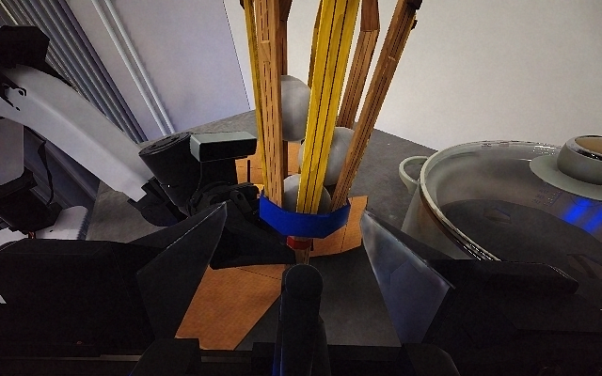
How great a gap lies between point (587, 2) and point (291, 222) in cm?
50.3

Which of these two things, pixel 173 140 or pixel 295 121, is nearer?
pixel 295 121

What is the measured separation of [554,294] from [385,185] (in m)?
0.41

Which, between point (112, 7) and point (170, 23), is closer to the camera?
point (112, 7)

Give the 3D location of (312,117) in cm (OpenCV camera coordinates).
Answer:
(0.5, -3.2, 9.7)

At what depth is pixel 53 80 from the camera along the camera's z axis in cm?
24.6

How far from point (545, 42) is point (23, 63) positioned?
28.23 inches

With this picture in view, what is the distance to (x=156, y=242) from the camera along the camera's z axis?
80mm

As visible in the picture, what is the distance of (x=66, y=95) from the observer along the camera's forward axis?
0.812ft

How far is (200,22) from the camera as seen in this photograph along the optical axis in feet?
4.06

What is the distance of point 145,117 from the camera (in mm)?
1310

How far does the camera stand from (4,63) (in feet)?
0.76

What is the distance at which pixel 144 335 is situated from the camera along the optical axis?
0.07 meters

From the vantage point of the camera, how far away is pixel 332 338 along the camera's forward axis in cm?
25.0

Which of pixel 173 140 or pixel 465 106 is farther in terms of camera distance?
pixel 465 106

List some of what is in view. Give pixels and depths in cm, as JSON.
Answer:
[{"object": "band", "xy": [274, 217], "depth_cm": 13.3}]

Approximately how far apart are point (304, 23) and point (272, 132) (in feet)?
2.81

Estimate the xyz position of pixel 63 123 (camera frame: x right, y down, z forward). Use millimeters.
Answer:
(-265, -72, 238)
